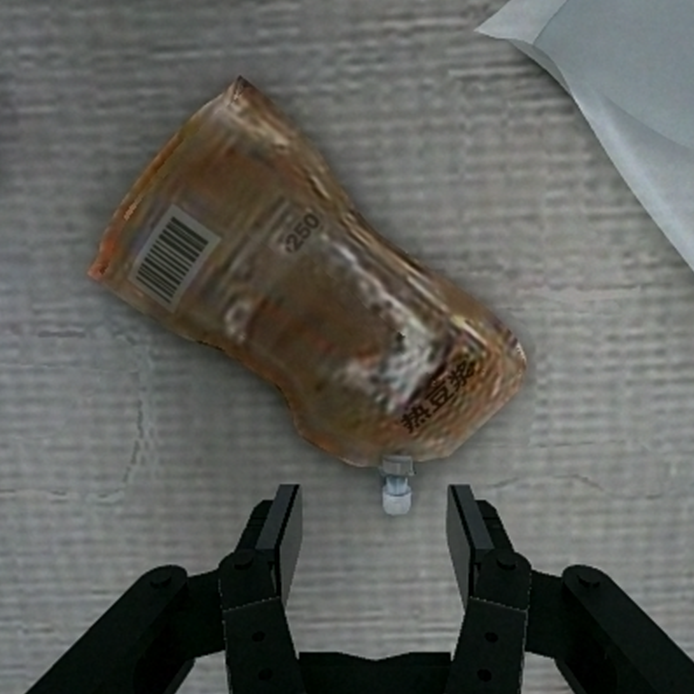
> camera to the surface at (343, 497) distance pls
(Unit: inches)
10.3 in
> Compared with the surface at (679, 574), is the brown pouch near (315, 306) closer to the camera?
yes
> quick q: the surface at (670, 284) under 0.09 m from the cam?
no
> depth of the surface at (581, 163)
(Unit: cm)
21.6 cm
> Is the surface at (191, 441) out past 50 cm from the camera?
no
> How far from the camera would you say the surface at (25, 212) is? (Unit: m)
0.238 m
